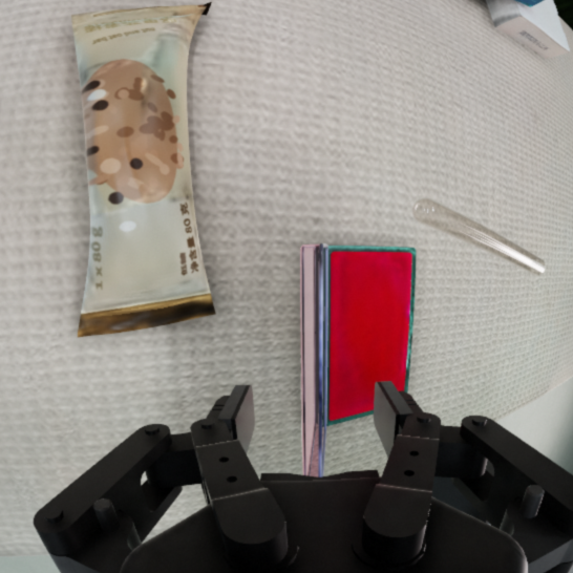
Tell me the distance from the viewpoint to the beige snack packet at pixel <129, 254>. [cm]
It's about 15.2 cm away.

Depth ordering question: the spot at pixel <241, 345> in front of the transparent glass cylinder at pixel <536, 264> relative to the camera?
yep

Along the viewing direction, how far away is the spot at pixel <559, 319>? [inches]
Depth: 14.4 in.

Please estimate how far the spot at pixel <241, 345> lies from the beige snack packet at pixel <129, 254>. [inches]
I get 3.5 in.

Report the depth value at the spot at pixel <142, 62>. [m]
0.139 m, roughly.

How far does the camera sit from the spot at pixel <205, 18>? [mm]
It's 173 mm away.

